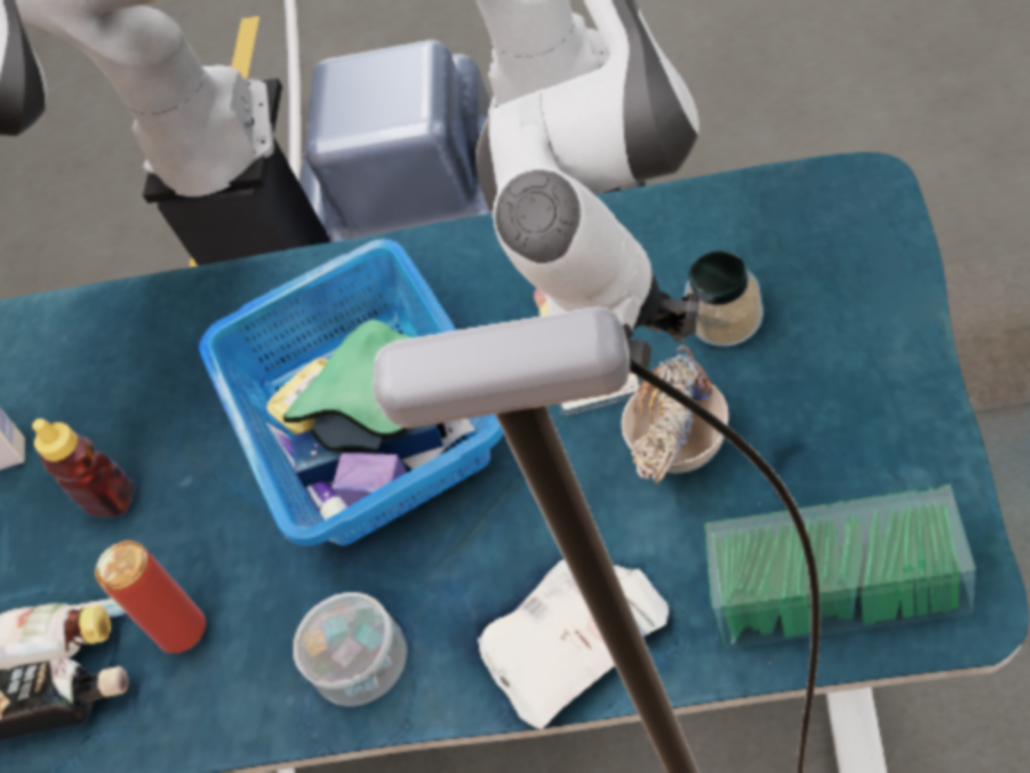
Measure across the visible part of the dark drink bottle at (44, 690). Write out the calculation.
Real size ≈ 7.3 cm
Opposite edges: (39, 662), (53, 729)
Size in pixels = sqrt((53 - 39)^2 + (729 - 662)^2) = 68 px
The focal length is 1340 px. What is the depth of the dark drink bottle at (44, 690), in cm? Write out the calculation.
Depth = focal length * real size / size in pixels = 1340 * 7.3 / 68 = 143.9 cm
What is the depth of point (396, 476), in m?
1.473
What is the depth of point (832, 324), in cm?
158.1
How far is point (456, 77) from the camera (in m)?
1.969
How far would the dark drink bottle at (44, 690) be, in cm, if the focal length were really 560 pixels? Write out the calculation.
Depth = focal length * real size / size in pixels = 560 * 7.3 / 68 = 60.1 cm
